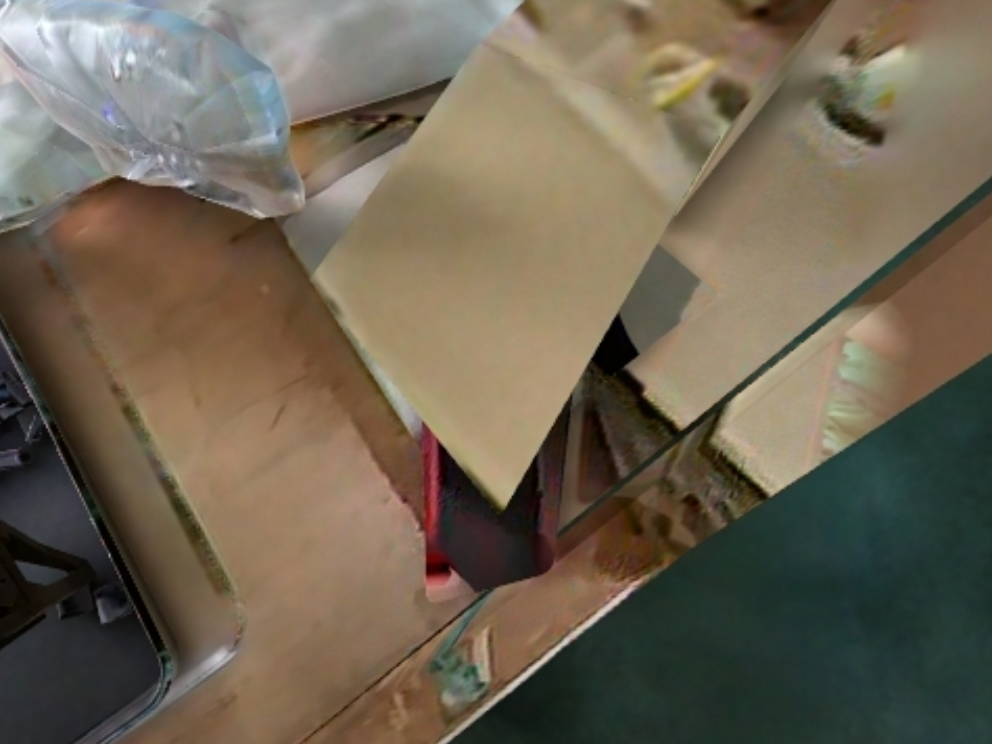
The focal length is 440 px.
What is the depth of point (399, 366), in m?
0.259
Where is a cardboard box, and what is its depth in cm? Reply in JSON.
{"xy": [612, 61], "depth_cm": 29.5}
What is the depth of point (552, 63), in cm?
29.4
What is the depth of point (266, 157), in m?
0.245
